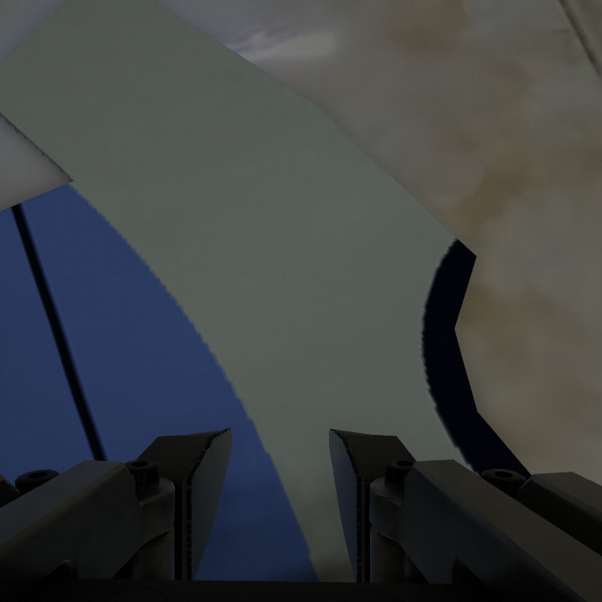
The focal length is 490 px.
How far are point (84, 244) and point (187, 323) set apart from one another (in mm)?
58

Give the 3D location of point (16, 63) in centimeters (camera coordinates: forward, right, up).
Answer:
(23.2, -13.6, 11.3)

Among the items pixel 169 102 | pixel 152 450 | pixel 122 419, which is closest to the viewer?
pixel 152 450

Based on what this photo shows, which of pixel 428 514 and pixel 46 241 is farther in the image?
pixel 46 241

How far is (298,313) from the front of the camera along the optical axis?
0.655 feet

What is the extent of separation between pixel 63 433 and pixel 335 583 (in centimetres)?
17.3

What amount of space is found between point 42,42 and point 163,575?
0.26 meters

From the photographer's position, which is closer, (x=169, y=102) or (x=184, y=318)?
(x=184, y=318)

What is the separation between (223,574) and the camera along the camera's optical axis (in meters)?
0.18

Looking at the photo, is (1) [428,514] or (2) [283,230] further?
(2) [283,230]

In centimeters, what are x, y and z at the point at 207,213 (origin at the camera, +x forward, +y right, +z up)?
(21.1, -4.0, 3.8)

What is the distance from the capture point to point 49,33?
0.771 feet

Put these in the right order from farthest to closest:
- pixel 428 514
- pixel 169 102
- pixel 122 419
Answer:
pixel 169 102, pixel 122 419, pixel 428 514

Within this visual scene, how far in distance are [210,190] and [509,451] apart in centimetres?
15.9

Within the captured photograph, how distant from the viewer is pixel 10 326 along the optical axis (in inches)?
7.87

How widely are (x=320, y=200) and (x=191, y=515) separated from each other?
0.510 feet

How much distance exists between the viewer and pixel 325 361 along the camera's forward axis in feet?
0.64

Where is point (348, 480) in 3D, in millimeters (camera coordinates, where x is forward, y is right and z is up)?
(92, 9, -34)

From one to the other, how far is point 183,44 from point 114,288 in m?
0.12

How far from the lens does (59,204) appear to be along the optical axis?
0.697 ft

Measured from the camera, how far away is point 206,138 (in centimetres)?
22.0

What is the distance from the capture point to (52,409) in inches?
7.51

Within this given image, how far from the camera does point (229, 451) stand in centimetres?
13.2
